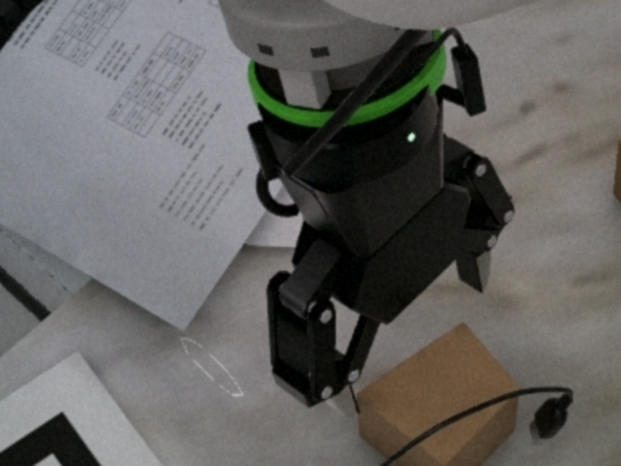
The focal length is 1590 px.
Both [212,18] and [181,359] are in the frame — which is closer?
[181,359]

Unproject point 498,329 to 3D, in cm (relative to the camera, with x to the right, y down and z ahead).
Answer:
(10.6, 5.4, 89.5)

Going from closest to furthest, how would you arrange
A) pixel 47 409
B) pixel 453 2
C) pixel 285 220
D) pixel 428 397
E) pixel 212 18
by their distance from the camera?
pixel 453 2 < pixel 428 397 < pixel 47 409 < pixel 285 220 < pixel 212 18

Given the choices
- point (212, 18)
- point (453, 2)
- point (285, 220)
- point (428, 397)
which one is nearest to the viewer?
point (453, 2)

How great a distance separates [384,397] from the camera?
0.82m

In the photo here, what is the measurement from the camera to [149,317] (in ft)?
2.98

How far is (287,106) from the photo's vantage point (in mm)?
668

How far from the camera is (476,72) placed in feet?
2.30

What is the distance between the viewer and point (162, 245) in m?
0.91

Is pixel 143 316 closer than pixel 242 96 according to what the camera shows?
Yes

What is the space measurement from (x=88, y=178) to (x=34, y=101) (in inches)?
2.86

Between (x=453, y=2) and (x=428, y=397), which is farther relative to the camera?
(x=428, y=397)

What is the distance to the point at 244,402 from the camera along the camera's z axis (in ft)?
2.89

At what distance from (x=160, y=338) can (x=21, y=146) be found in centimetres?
15.7

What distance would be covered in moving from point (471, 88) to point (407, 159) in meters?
0.06

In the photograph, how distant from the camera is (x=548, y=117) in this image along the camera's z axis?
97.0 cm

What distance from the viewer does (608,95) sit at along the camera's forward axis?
3.204ft

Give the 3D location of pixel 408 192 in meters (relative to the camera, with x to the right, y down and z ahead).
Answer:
(0.044, -0.018, 0.711)

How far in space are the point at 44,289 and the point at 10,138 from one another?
0.10m

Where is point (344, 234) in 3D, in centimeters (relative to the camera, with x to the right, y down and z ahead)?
(1.5, 0.1, 70.2)

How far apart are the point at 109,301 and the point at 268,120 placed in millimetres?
276

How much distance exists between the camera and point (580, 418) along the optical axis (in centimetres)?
86.3

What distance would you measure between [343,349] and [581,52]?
0.839 ft
